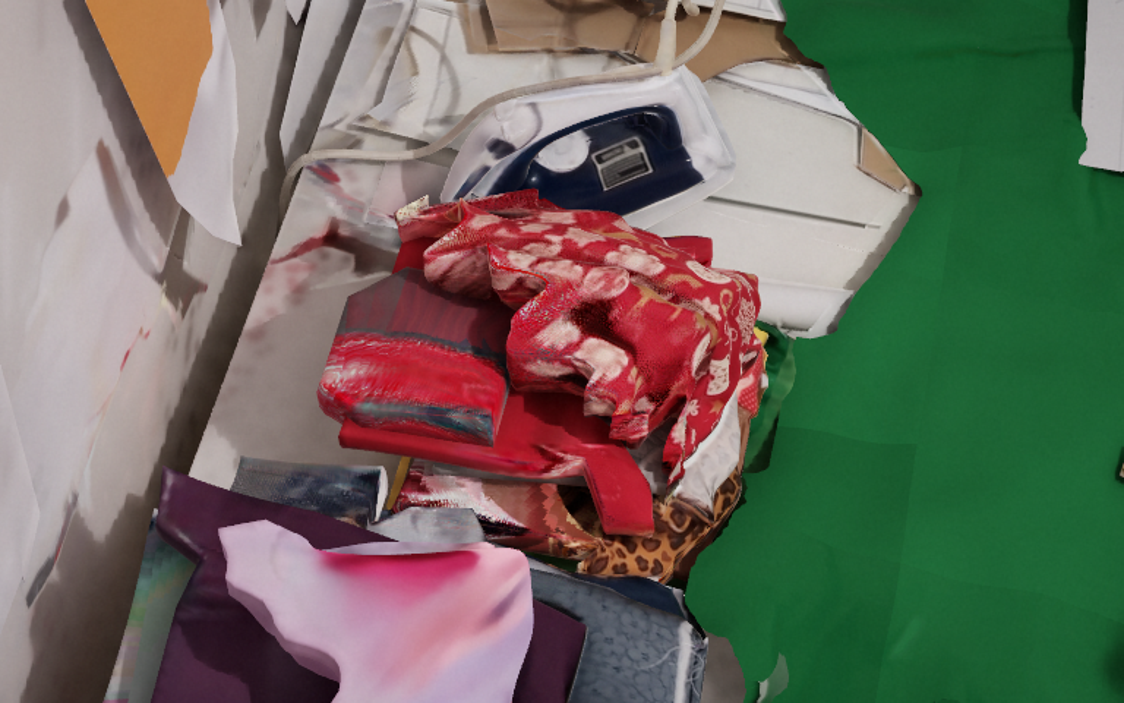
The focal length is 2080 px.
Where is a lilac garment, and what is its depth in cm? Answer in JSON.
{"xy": [420, 615], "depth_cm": 115.8}
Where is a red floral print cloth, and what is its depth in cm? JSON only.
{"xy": [395, 350], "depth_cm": 137.2}
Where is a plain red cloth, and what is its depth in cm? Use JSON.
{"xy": [568, 444], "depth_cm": 137.1}
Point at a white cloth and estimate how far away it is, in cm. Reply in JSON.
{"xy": [723, 443], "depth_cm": 141.7}
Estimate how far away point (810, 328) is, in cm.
155.9
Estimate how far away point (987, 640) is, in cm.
140.4
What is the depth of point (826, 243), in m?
1.62
